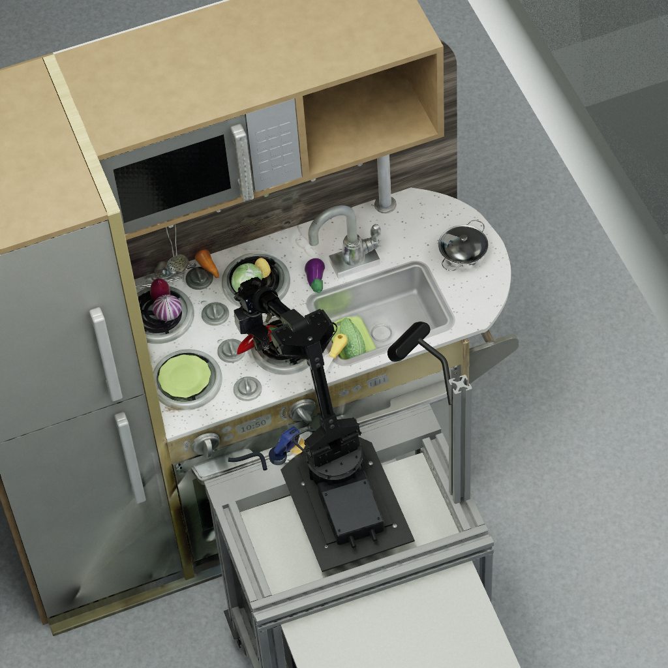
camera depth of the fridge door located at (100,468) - 4.05 metres
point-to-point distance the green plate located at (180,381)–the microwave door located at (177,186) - 0.52 metres
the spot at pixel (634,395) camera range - 4.70 metres
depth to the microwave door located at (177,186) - 3.70 metres
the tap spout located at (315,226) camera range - 4.10 metres
